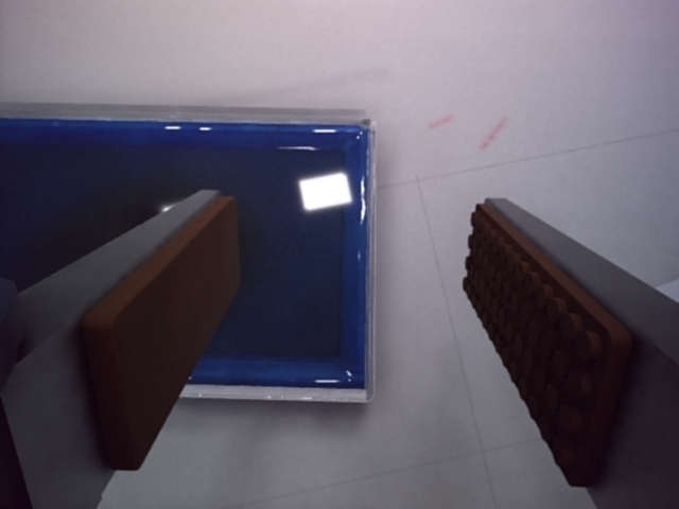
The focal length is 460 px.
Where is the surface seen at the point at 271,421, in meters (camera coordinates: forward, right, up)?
(0.144, -0.021, -0.052)

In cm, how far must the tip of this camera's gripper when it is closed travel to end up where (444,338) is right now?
6.5

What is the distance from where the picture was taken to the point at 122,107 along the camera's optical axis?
0.160m

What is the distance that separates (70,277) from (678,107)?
202 millimetres

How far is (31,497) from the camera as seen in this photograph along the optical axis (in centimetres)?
3.9

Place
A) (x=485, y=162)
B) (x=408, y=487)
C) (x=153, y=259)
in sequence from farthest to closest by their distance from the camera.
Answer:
(x=485, y=162) > (x=408, y=487) > (x=153, y=259)

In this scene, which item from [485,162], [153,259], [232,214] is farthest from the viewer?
[485,162]

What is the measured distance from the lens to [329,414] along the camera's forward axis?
0.144 metres

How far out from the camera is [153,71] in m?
0.174

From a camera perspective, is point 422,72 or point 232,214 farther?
point 422,72

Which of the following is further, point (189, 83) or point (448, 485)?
point (189, 83)

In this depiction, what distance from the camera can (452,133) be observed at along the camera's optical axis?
167mm

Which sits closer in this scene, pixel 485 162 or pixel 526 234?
pixel 526 234

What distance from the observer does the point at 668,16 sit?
0.586 ft

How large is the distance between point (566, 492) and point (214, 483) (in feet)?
0.347

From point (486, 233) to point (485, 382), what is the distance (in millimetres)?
79

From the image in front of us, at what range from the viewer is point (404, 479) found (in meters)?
0.140

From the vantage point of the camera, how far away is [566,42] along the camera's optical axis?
176mm

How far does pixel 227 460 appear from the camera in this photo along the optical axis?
14.1 cm

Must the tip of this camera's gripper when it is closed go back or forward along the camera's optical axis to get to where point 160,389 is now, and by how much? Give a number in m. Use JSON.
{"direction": "back", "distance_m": 0.042}

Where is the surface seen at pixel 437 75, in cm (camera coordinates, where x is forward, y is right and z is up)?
(17.3, 3.7, 6.7)

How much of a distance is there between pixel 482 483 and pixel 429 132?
0.385 ft

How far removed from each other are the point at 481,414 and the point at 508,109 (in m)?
0.108

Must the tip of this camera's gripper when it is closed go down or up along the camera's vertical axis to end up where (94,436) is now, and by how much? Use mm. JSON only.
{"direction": "down", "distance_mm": 22}

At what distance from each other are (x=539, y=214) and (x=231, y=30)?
0.134 meters

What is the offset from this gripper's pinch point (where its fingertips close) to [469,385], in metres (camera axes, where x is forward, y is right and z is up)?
(0.045, 0.039, -0.044)

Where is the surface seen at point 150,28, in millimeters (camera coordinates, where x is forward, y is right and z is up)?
(179, -73, 88)
